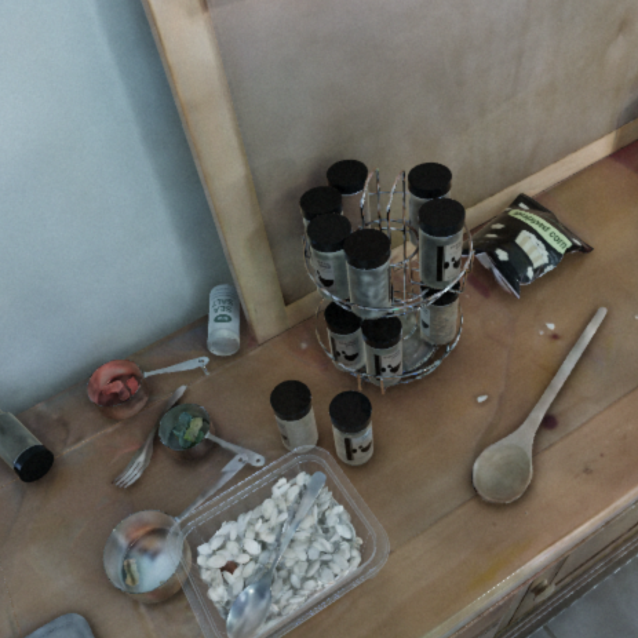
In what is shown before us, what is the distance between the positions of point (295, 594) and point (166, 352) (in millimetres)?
364

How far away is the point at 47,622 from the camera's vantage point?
2.109ft

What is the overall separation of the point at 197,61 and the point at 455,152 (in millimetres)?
379

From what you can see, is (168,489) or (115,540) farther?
(168,489)

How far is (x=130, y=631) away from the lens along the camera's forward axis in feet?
2.07

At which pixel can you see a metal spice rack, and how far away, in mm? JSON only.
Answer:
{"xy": [416, 347], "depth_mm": 798}

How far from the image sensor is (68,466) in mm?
752

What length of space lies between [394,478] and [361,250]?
0.27 metres

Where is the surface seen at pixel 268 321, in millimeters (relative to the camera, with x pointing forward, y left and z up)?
(819, 66, -3)

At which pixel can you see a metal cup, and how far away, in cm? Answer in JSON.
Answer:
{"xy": [95, 396], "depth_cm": 80.2}

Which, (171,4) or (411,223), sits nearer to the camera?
(171,4)

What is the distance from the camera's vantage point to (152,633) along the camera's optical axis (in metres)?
0.63

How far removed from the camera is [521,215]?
88.3cm

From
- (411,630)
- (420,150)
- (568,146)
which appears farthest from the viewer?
(568,146)

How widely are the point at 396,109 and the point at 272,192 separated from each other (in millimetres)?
170

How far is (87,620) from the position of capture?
2.102 ft

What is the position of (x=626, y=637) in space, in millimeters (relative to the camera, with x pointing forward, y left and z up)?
(1378, -635, -660)

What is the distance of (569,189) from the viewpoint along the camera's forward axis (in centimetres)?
96.6

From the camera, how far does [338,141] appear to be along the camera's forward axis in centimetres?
70.5

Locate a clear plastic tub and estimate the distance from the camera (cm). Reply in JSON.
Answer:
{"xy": [183, 538], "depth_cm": 62.4}
